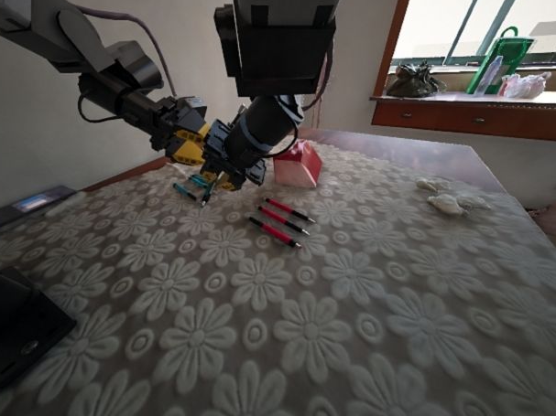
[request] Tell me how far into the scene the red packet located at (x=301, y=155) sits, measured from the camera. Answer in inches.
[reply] 16.5 in
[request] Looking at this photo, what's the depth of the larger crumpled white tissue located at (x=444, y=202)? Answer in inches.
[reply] 13.9 in
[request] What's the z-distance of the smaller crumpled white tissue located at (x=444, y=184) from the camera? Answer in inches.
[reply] 16.3 in
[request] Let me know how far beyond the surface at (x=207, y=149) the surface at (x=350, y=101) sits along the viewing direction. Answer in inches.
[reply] 50.7 in
